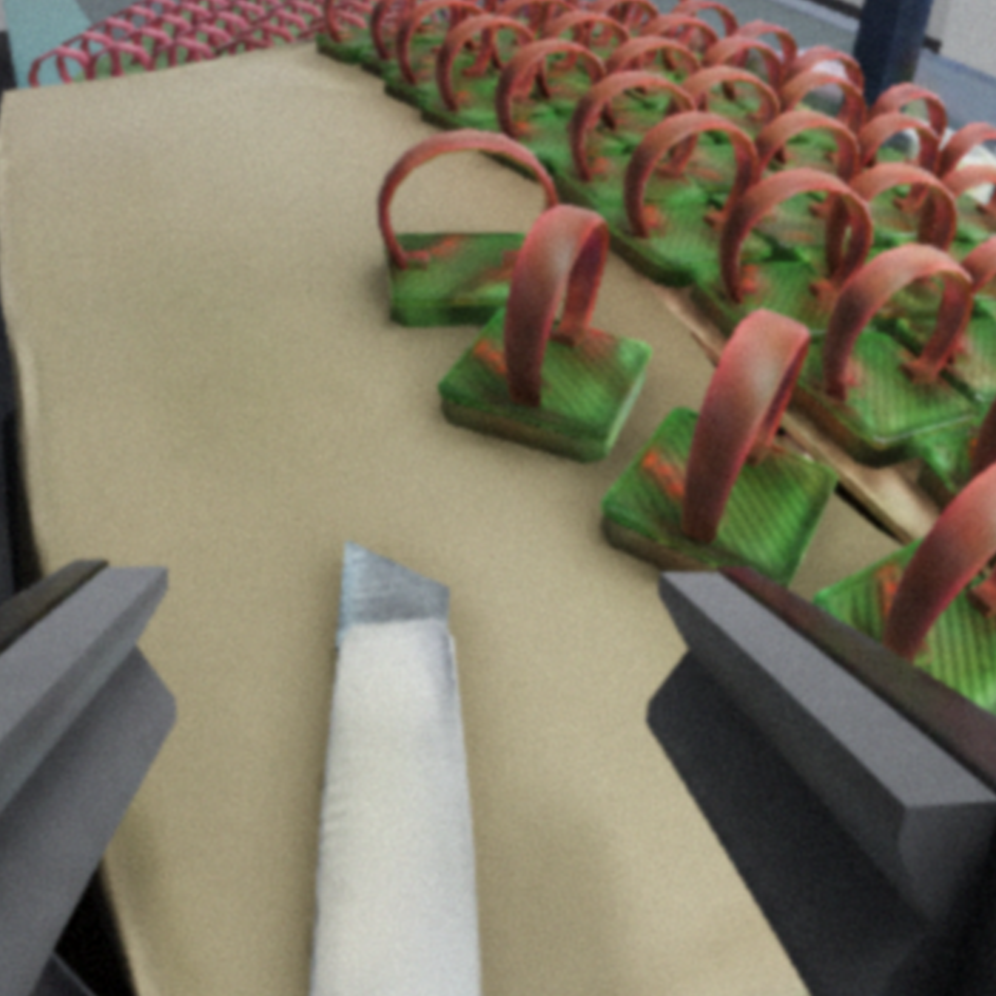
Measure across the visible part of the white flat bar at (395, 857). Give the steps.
Real size ≈ 2.3 cm
Endpoints: (319, 861), (474, 853)
Size in pixels = √((474 - 319)² + (861 - 853)²) = 155 px
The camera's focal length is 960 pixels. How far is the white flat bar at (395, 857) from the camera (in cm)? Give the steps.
Depth = focal length · real size / size in pixels = 960 · 2.3 / 155 = 14.2 cm
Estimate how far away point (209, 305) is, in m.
0.261
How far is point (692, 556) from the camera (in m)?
0.187
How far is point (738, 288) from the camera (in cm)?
24.5
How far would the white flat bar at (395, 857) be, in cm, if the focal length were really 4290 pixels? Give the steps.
Depth = focal length · real size / size in pixels = 4290 · 2.3 / 155 = 63.7 cm
